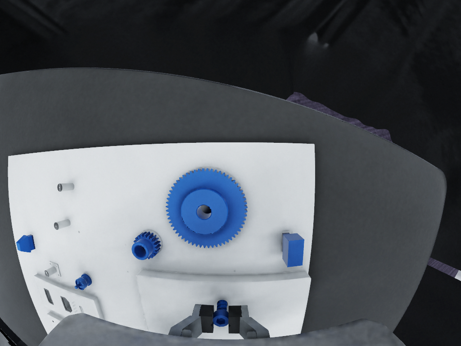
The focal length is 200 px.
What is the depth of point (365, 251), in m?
0.167
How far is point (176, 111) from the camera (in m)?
0.168
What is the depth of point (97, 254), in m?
0.161
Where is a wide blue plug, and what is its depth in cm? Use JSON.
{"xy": [290, 248], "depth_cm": 13.4}
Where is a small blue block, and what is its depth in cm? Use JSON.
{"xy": [28, 246], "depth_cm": 14.9}
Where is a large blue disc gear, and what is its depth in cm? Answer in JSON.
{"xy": [199, 183], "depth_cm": 15.0}
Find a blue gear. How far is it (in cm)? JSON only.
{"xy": [143, 243], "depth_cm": 14.2}
